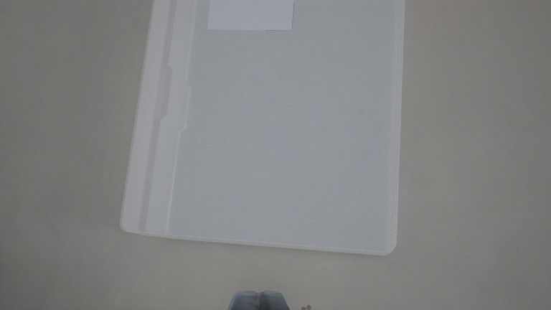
(1) left or right of the jaws: the spot at (450,263)
Solution: Right
(2) Should the hand be moved left or right to match up with the spot at (37,219)?
Solution: Left
(3) To grab the spot at (497,238), do I steer left or right?
Solution: Right
(4) Along the gripper's axis, how far is the spot at (497,238) ahead of the jaws, in m?
Solution: 0.056 meters
(5) Give the depth of the spot at (450,263) relative to the camera. Give it in m.
Solution: 0.181 meters
